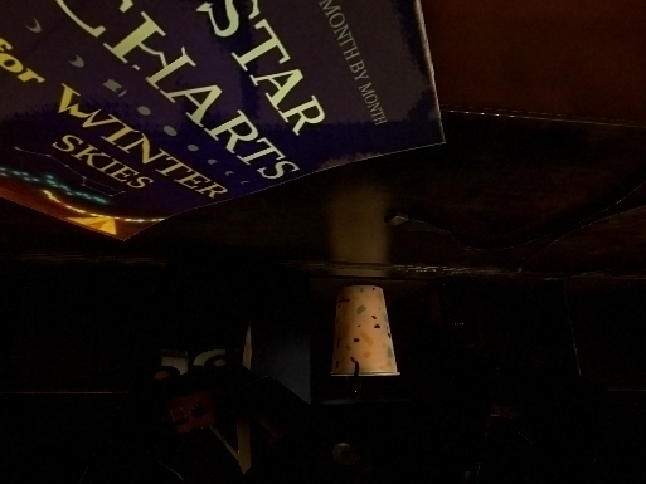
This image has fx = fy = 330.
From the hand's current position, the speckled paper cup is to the right.
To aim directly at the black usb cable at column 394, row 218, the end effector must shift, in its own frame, up.
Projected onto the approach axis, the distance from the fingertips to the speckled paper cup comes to 19.5 cm.
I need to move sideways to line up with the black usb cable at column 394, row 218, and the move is 6.0 cm right.
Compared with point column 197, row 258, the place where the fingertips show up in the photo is lower.
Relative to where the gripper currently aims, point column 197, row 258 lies 9.8 cm left and 0.1 cm up.
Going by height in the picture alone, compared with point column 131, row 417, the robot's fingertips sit higher.
